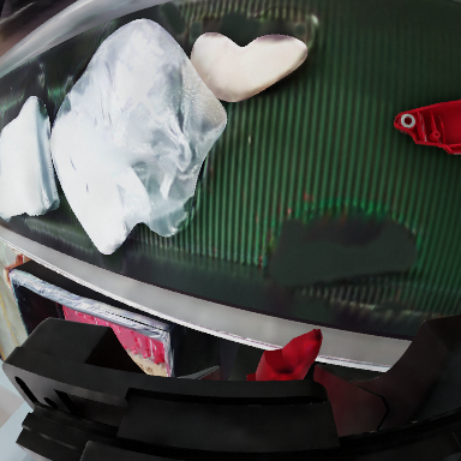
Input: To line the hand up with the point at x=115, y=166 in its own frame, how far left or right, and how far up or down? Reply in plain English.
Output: The alignment correction needed for the point at x=115, y=166 in gripper coordinates is 148 millimeters to the left and 98 millimeters up.
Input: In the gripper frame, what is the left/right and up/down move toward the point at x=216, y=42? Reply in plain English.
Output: You point straight at the point at x=216, y=42 after moving 40 millimeters to the left and 203 millimeters up.
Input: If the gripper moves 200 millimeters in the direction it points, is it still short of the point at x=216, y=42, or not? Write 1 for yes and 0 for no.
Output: 0
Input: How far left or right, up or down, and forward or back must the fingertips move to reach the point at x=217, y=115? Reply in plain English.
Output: The gripper-frame move from the fingertips to the point at x=217, y=115 is 34 millimeters to the left, 136 millimeters up and 104 millimeters forward.
